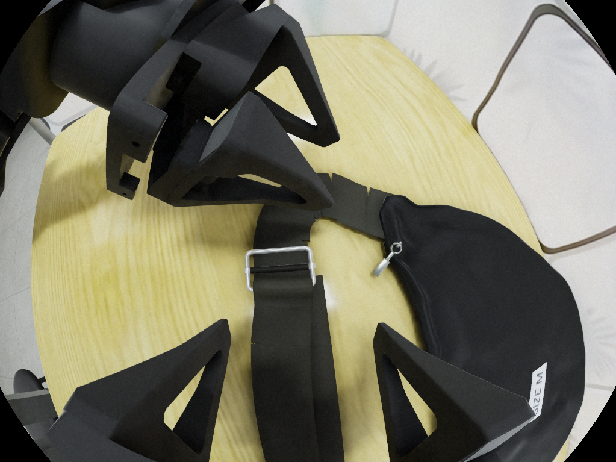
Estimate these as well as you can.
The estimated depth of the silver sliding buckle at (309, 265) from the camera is 15.1 centimetres.
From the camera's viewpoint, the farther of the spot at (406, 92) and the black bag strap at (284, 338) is the spot at (406, 92).
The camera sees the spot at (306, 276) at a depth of 14.9 centimetres.
